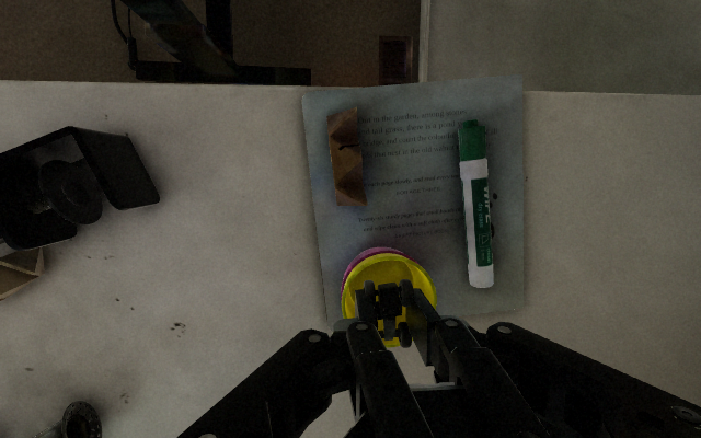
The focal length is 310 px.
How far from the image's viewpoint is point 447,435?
7.4 cm

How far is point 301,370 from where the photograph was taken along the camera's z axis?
0.324 ft

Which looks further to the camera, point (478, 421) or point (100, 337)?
point (100, 337)

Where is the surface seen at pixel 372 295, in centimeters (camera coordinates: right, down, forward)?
(1.1, 3.8, 15.4)

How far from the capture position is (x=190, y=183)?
231 mm

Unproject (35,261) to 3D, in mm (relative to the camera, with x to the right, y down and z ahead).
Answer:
(-222, 30, 217)

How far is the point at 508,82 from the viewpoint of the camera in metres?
0.22

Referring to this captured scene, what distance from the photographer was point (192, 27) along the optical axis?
788 mm

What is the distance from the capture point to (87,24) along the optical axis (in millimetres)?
1143

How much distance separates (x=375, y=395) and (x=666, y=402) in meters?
0.08

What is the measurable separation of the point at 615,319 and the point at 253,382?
0.33 meters

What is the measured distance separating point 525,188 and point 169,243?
11.20 inches

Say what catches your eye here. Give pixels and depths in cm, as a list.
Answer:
- green marker [471, 208]: 21.8 cm

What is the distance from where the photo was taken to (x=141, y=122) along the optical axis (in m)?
0.22

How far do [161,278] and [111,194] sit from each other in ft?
0.28

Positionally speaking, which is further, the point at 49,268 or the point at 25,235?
the point at 49,268

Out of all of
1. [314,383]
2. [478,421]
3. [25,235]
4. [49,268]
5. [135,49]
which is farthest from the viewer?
[135,49]

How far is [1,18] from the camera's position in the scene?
1.12 meters
